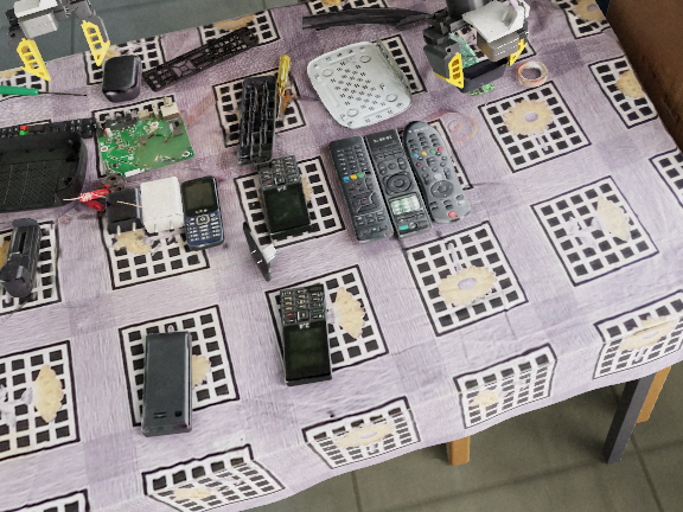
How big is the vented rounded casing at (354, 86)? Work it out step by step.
Real size ≈ 12.7 cm
Edges: (322, 103), (398, 65)
Size in pixels = √((398 − 322)² + (103 − 65)²) = 85 px
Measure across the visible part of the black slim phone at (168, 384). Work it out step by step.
Real size ≈ 5.6 cm
Edges: (143, 384), (192, 384)
Size in pixels = 192 − 143 = 49 px
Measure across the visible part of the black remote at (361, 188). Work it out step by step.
Real size ≈ 4.9 cm
Edges: (344, 194), (378, 183)
Size in pixels = √((378 − 344)² + (194 − 183)²) = 36 px
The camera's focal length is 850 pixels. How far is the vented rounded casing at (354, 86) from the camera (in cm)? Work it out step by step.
Depth = focal length × real size ÷ size in pixels = 850 × 12.7 ÷ 85 = 127.0 cm
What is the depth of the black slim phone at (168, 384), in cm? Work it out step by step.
Depth = focal length × real size ÷ size in pixels = 850 × 5.6 ÷ 49 = 97.1 cm
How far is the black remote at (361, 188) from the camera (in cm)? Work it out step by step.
Depth = focal length × real size ÷ size in pixels = 850 × 4.9 ÷ 36 = 115.7 cm
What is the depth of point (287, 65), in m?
1.311
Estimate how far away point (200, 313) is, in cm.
107.2
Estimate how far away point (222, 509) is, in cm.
105.2
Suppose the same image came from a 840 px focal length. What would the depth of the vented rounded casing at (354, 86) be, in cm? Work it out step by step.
Depth = focal length × real size ÷ size in pixels = 840 × 12.7 ÷ 85 = 125.5 cm
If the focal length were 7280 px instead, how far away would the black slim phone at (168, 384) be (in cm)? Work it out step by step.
Depth = focal length × real size ÷ size in pixels = 7280 × 5.6 ÷ 49 = 832.0 cm
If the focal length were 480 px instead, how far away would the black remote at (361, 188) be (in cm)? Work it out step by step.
Depth = focal length × real size ÷ size in pixels = 480 × 4.9 ÷ 36 = 65.3 cm
